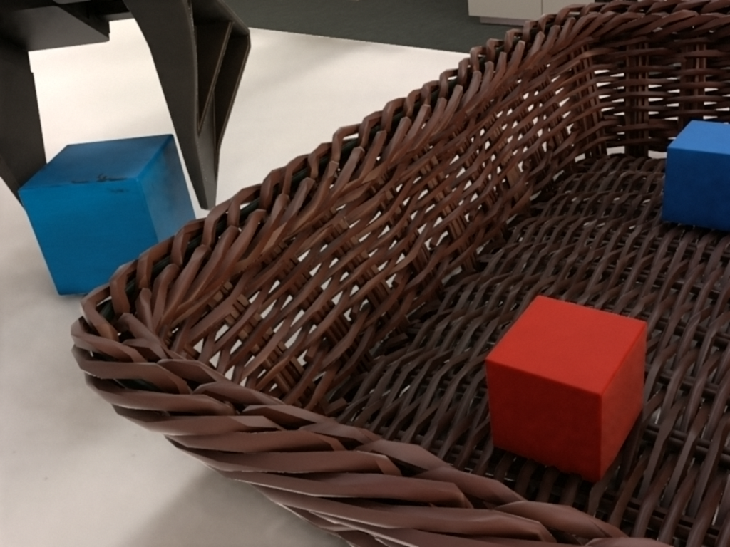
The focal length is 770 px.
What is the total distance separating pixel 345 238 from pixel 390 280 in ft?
0.218

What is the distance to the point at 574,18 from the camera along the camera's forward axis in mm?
348

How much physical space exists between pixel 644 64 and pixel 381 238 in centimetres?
16.9

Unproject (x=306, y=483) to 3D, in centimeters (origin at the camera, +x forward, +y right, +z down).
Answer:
(12.5, -1.0, 3.4)

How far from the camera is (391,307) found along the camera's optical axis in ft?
0.837

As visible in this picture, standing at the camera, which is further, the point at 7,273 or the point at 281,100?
the point at 281,100

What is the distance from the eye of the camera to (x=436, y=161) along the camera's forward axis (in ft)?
0.923

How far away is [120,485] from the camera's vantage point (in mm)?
225

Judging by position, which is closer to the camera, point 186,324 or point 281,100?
point 186,324

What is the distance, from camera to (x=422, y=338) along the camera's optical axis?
25.0cm

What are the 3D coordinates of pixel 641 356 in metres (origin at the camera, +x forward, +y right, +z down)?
(0.186, 0.067, 0.020)

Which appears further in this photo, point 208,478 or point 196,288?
point 208,478

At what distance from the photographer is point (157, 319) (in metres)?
0.185

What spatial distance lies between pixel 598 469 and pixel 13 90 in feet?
0.930

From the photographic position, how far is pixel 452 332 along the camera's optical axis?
9.61 inches

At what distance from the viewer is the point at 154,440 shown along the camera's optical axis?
24.0cm

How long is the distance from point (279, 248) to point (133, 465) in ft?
0.260
